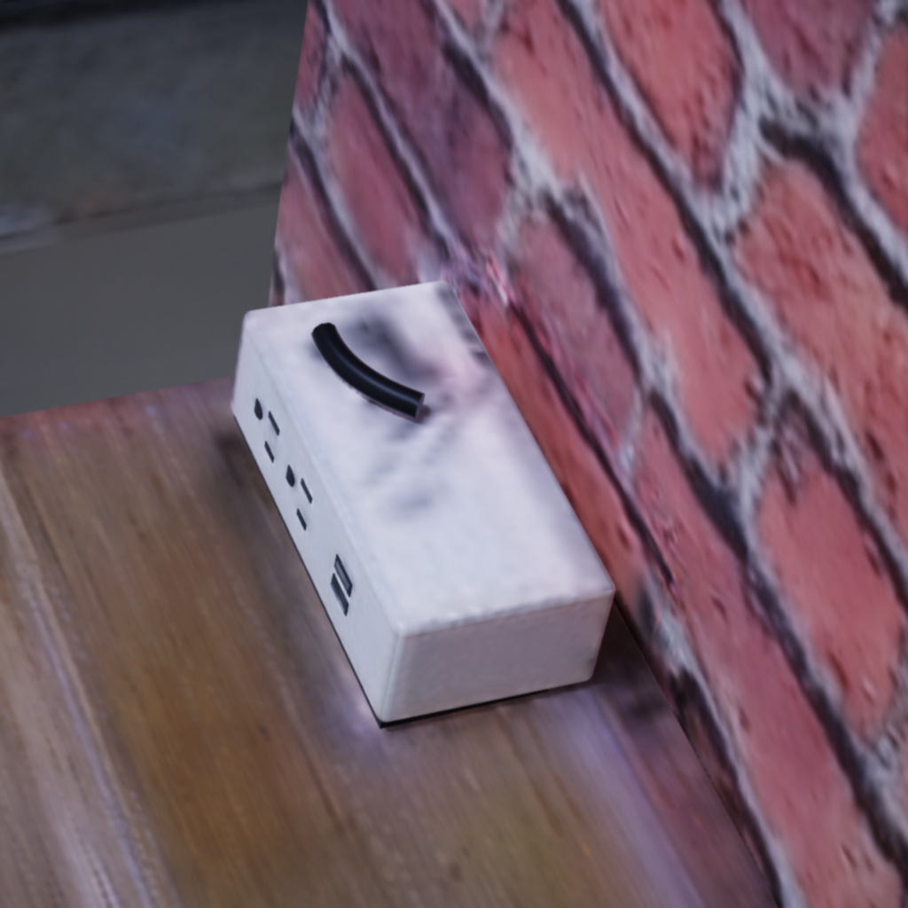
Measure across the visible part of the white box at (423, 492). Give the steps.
Actual size ≈ 8.2 cm
Edges: (297, 552), (535, 440)
Apparent size = √((535 - 297)² + (552 - 440)²) = 263 px
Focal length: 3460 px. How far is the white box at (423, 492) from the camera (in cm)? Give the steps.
Distance = focal length · actual size / apparent size = 3460 · 8.2 / 263 = 107.9 cm
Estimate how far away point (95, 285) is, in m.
2.412
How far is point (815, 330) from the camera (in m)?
0.935
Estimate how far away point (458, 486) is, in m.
1.051
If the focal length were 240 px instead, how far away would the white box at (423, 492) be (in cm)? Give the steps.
Distance = focal length · actual size / apparent size = 240 · 8.2 / 263 = 7.5 cm
